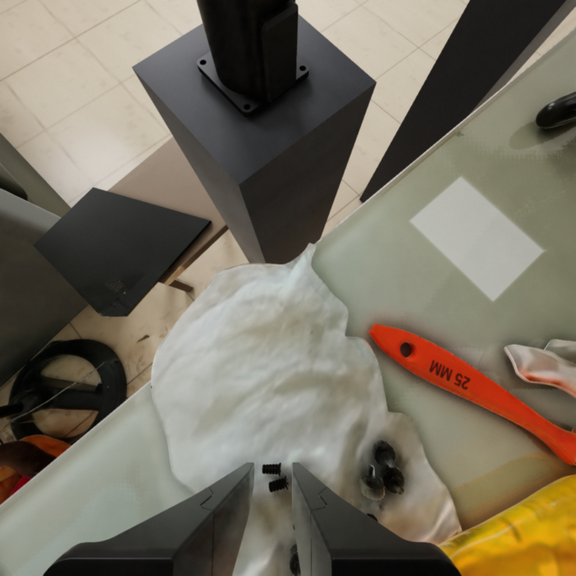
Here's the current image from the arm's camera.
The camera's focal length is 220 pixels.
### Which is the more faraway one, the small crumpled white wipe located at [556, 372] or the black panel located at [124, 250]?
the black panel

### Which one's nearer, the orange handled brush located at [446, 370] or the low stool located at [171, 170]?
the orange handled brush

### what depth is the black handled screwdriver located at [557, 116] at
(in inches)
approx. 5.8in

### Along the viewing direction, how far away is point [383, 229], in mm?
approx. 147mm

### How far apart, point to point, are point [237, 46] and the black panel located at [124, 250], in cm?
approx. 54.0cm

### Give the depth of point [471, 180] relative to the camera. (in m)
approx. 0.154m

